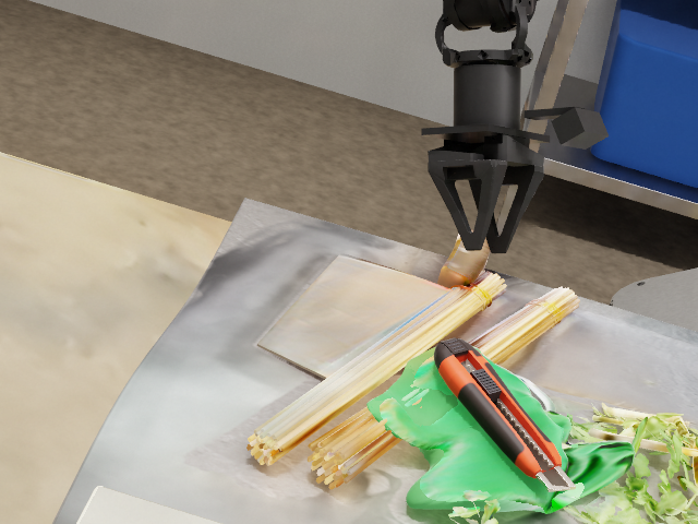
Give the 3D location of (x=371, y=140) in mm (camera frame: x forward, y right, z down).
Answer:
(3347, 45, -242)

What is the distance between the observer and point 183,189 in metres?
2.97

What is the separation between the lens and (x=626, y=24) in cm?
298.2

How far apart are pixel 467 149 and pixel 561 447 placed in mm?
297

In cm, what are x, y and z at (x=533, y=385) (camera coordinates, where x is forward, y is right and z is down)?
(136.1, 15.0, 10.0)

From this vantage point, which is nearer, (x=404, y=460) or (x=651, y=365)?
(x=404, y=460)

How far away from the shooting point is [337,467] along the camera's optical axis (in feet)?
3.84

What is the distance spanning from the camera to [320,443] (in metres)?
1.17

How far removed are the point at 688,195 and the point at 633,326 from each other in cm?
155.7

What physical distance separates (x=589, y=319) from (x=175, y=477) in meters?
0.49

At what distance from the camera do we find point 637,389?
4.612 ft

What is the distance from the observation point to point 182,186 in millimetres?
2976

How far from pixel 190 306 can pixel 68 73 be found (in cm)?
201.1

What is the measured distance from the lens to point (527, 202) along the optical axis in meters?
1.44

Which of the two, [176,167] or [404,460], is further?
[176,167]

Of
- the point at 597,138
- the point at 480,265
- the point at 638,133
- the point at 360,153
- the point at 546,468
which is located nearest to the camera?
the point at 546,468

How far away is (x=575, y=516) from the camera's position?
122.0 cm
